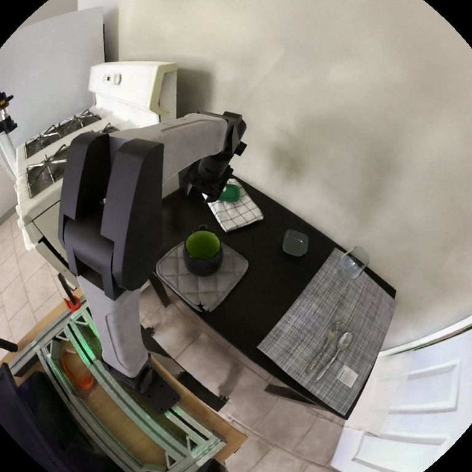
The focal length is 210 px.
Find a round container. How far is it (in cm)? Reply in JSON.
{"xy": [202, 264], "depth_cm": 46.7}
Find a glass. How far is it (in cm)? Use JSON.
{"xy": [350, 260], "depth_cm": 54.4}
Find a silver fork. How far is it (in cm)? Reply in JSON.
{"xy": [310, 365], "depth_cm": 43.7}
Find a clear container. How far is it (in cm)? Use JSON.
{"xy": [300, 246], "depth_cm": 66.6}
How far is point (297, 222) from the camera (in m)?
0.732
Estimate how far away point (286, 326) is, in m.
0.501
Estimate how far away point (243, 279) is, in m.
0.571
